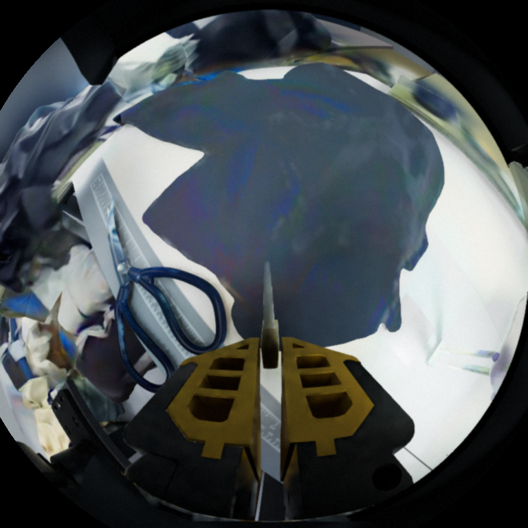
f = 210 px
- the dark blue handled scissors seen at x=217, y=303 forward distance from tips along the gripper's pointing direction: 2.5 inches.
- the dark blue handled scissors left/right of gripper: Left.
